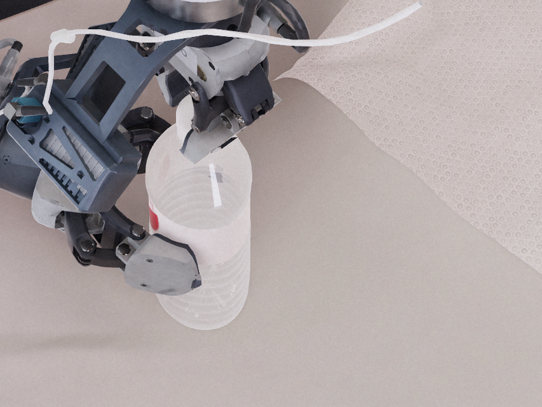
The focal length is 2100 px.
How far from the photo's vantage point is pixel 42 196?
128.7 centimetres

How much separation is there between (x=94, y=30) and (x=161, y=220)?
33.4cm

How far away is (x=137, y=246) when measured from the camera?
1284mm

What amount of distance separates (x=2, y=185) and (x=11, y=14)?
1.581ft

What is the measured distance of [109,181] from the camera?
1.064m

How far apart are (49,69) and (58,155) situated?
77mm

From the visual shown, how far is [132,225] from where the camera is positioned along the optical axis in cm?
128.2

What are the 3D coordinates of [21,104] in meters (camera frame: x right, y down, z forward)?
(-0.126, -0.050, 1.067)

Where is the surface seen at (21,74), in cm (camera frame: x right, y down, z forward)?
(-15.1, -7.8, 127.6)

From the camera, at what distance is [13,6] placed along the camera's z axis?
5.777 ft

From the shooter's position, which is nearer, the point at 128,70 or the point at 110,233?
the point at 128,70

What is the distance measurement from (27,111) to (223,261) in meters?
0.270

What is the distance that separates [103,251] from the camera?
4.235 ft

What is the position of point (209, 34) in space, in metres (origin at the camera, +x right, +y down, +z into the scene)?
(-0.026, -0.072, 0.900)

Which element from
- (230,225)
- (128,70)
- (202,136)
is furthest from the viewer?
(230,225)

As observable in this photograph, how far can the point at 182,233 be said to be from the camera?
1.266 meters

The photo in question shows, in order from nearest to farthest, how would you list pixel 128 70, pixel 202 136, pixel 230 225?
pixel 128 70, pixel 202 136, pixel 230 225

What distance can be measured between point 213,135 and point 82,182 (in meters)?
0.113

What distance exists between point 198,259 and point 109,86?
13.6 centimetres

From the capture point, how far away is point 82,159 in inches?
42.05

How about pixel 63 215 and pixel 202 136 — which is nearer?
pixel 202 136

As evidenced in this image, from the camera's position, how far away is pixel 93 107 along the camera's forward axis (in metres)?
1.086
